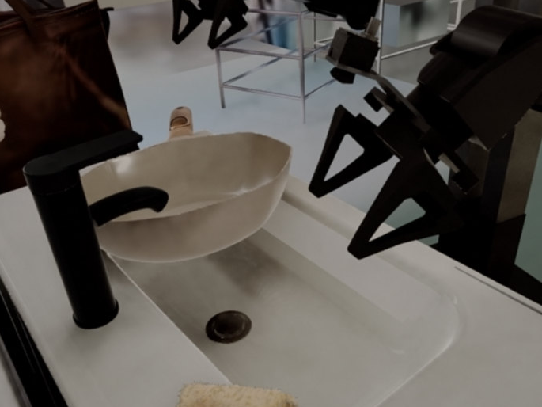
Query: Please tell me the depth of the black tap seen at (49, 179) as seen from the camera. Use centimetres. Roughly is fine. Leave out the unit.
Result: 43
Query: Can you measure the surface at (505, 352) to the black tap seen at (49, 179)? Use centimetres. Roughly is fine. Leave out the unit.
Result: 43
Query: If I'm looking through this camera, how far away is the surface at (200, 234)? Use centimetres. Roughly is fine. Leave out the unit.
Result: 57
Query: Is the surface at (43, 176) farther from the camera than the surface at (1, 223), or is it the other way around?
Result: surface at (1, 223)
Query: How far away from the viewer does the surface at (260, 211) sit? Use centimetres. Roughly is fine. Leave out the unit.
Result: 60
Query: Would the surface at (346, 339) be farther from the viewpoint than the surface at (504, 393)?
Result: yes
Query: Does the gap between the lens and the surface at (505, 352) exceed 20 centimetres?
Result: yes
